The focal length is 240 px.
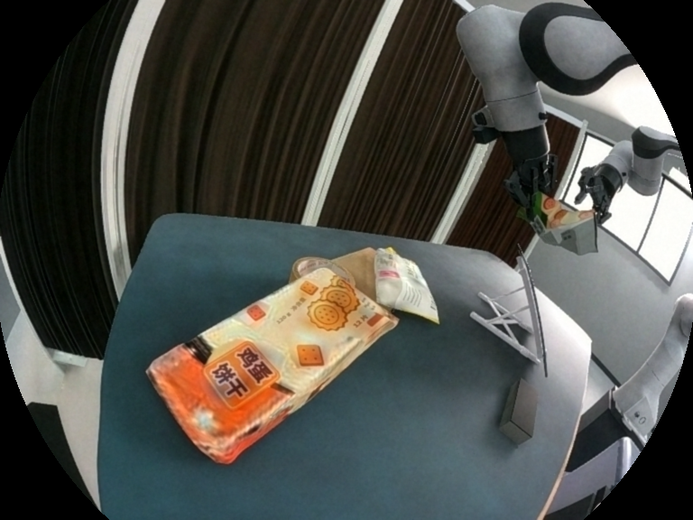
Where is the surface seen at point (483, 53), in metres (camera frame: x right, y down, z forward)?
(0.170, -0.257, 0.189)

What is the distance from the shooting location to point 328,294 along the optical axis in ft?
0.80

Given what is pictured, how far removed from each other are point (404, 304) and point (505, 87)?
0.36 meters

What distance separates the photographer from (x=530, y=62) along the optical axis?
5.20 inches

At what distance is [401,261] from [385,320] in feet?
0.90

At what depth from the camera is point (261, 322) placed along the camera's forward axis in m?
0.20

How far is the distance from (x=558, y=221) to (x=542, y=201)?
43mm

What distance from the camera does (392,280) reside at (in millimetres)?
412

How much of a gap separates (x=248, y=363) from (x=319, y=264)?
21.4 cm

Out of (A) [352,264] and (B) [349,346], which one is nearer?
(B) [349,346]

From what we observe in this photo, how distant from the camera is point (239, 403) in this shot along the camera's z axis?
0.14 metres

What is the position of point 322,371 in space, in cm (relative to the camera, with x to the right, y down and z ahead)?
(-1.9, 8.9, 18.0)

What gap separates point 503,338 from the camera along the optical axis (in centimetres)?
42.4

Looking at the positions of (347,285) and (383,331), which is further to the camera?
(347,285)

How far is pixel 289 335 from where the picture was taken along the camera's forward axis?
0.656 ft

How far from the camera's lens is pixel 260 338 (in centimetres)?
19.1

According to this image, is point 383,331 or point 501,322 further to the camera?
point 501,322

